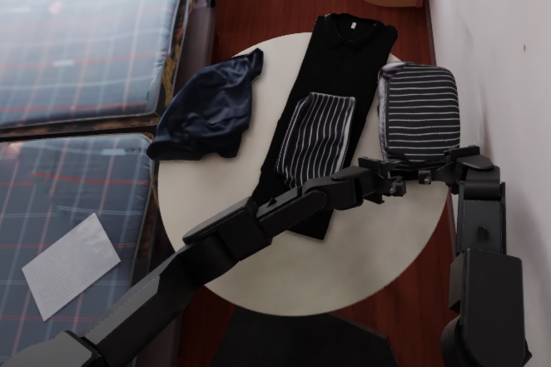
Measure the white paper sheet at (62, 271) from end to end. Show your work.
Actual span ≈ 29.8 cm
Opposite edges: (32, 295), (107, 237)
Apparent span = √((107 - 32)² + (295 - 237)²) = 95 px
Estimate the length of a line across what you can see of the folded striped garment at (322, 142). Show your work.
Actual span ≈ 17.5 cm
Opposite edges: (286, 131), (346, 150)
Apparent span = √((346 - 286)² + (150 - 131)²) = 63 px
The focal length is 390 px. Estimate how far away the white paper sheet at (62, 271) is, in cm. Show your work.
Distance from the camera = focal length · actual span / apparent span = 390 · 29.8 / 95 = 122.3 cm
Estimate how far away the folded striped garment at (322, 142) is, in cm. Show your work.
Distance from the camera = focal length · actual span / apparent span = 390 · 17.5 / 63 = 108.3 cm
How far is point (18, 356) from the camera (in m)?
0.572
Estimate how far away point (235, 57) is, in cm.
121.1
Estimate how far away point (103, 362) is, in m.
0.606
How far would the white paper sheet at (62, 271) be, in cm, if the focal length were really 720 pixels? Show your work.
Distance from the camera = focal length · actual span / apparent span = 720 · 29.8 / 95 = 225.9 cm
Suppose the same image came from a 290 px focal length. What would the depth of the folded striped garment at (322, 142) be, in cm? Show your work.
Distance from the camera = focal length · actual span / apparent span = 290 · 17.5 / 63 = 80.6 cm
